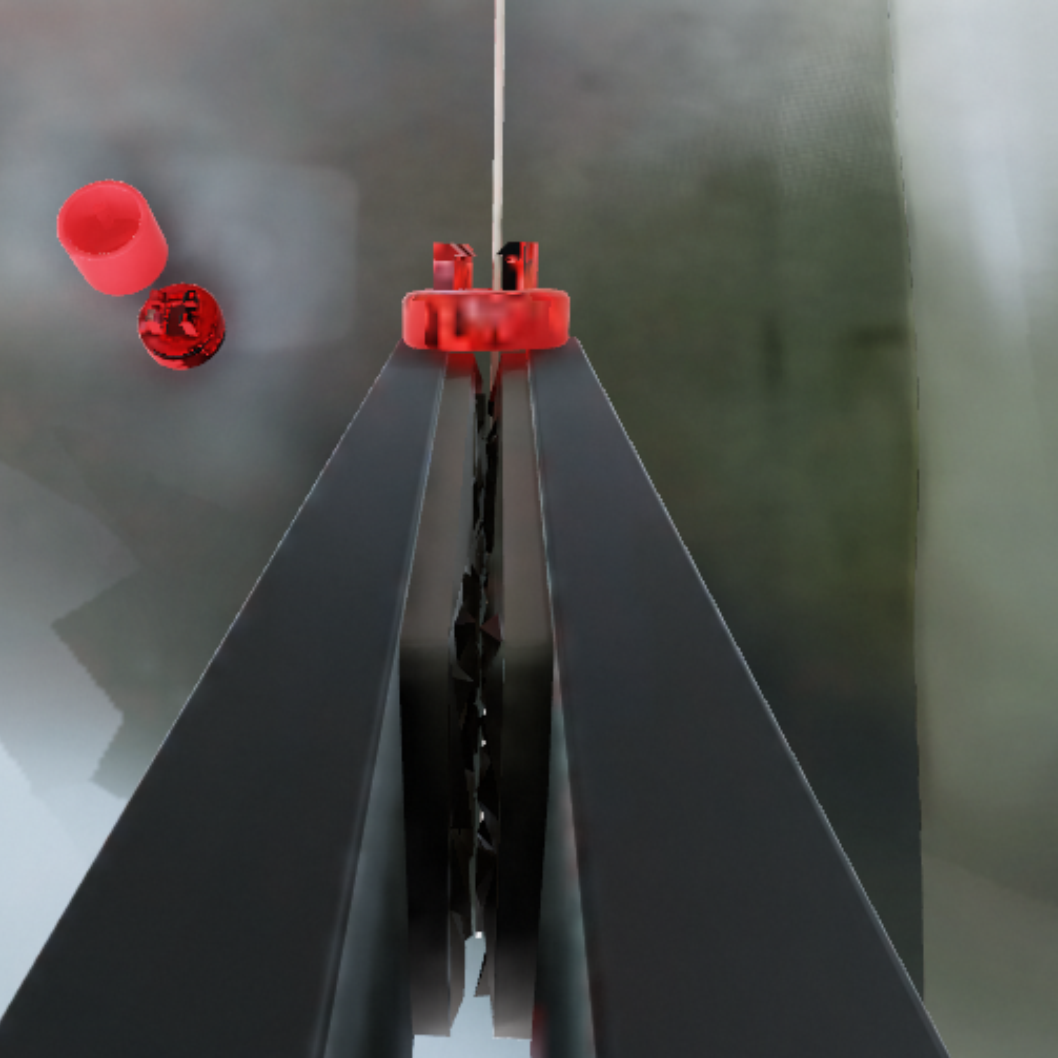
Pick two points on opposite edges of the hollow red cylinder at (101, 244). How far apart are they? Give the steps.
Actual size ≈ 1.4 cm
Opposite edges: (75, 262), (151, 212)
Size in the image = √((151 − 75)² + (262 − 212)²) = 91 px
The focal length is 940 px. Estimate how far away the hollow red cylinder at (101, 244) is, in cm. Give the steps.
Distance from the camera = focal length × actual size / size in the image = 940 × 1.4 / 91 = 14.5 cm
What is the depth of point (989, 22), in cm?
15.4
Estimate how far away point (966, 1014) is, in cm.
11.7
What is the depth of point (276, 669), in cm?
3.5
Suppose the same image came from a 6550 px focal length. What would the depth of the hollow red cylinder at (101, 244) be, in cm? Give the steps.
Distance from the camera = focal length × actual size / size in the image = 6550 × 1.4 / 91 = 100.8 cm
